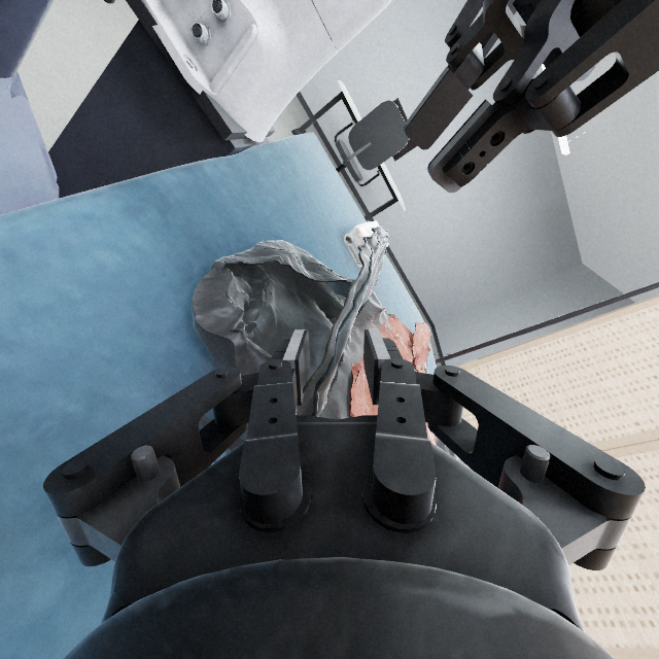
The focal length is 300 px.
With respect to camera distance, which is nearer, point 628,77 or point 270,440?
point 270,440

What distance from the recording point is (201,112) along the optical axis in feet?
1.136

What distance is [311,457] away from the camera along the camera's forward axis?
0.073 meters

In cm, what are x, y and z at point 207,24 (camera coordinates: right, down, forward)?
(-12.5, -31.3, 30.8)

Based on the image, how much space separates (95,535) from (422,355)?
1.252 ft

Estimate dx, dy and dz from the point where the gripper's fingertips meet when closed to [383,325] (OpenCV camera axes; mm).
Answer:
(62, -16, 209)

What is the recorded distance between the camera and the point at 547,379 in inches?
45.11

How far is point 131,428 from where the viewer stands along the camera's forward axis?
0.083m

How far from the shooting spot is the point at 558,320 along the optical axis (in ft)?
3.828

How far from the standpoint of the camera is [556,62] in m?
0.112

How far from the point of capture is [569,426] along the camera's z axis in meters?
1.036

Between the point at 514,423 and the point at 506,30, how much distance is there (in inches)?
7.75

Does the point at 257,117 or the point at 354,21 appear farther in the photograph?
the point at 257,117

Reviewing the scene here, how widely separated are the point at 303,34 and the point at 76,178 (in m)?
0.347

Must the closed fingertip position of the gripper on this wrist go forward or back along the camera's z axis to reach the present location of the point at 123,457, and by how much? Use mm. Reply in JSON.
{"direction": "back", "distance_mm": 81}

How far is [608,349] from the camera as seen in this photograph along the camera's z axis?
108.4 cm

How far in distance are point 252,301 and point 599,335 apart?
4.564 ft

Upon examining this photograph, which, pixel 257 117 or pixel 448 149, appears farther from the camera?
pixel 257 117

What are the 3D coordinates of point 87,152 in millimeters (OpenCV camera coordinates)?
(-314, -229, 389)

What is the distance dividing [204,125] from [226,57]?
0.070 metres

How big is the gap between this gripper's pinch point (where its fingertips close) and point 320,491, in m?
0.093

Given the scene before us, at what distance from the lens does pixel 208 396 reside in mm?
97

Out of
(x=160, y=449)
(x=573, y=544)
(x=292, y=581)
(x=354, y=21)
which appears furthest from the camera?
(x=354, y=21)

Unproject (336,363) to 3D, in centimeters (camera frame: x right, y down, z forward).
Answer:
(0.3, 1.7, 14.4)

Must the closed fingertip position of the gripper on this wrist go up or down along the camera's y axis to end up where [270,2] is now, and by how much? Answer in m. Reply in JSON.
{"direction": "up", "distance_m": 0.336}

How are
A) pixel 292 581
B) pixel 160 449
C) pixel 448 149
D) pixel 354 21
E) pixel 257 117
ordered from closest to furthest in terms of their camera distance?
1. pixel 292 581
2. pixel 160 449
3. pixel 448 149
4. pixel 354 21
5. pixel 257 117

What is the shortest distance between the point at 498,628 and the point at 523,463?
0.061 meters
